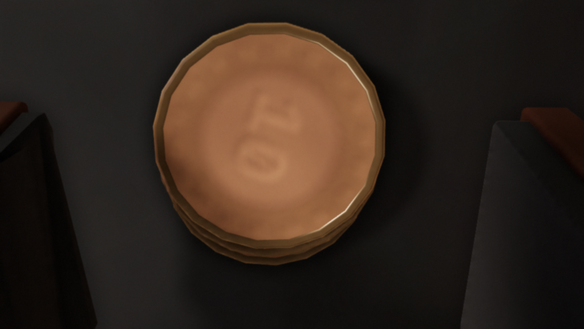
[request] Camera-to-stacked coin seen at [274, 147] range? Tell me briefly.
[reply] Roughly 7.5 centimeters.
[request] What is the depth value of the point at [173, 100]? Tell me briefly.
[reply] 7.3 centimeters, roughly.
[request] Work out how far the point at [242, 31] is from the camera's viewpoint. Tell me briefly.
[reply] Roughly 7.1 centimeters.
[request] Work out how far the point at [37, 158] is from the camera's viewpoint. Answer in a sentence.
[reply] The point at [37, 158] sits about 5.8 centimeters away.
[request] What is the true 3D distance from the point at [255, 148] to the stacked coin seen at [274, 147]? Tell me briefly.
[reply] Roughly 0.2 centimeters in a straight line.
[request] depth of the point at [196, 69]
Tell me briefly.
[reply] Roughly 7.2 centimeters.
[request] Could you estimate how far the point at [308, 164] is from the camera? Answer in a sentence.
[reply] The depth is 7.6 centimeters.
